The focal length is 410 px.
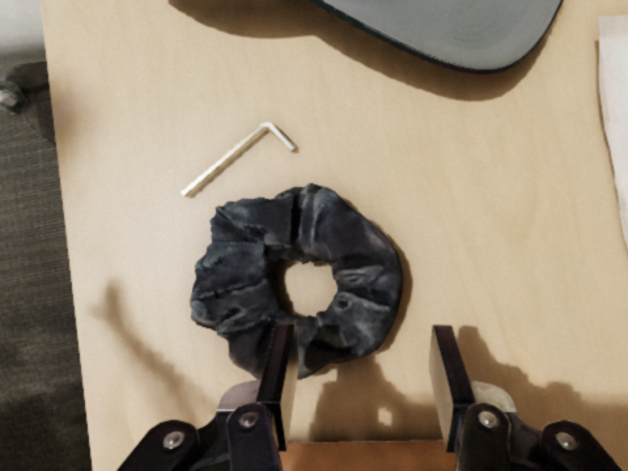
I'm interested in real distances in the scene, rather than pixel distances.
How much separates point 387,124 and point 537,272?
10.8cm

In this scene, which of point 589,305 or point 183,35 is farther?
point 183,35

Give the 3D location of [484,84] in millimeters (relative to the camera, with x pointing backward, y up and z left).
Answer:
(-210, 81, -91)

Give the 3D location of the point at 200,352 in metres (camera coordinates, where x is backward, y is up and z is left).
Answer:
(-0.207, -0.058, 0.055)

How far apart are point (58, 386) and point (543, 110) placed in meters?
1.132

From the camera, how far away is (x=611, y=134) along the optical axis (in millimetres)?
194

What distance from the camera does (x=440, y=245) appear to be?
203 millimetres

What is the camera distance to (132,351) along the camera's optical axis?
0.210 meters

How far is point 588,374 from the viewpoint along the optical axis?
18.9 cm

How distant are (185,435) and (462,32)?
0.201 metres

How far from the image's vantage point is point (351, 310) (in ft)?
0.598

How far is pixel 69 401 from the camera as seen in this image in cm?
98.9

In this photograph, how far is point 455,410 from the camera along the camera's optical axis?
0.115 meters

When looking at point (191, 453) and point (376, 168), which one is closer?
point (191, 453)

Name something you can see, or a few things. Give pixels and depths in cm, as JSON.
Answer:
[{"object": "hex key", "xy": [185, 192], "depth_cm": 21.2}, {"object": "dark scrunchie", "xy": [297, 217], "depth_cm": 19.2}]

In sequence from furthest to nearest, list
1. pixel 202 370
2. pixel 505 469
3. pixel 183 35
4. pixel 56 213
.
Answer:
pixel 56 213, pixel 183 35, pixel 202 370, pixel 505 469

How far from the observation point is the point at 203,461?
0.357 ft

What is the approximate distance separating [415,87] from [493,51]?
1.62 inches
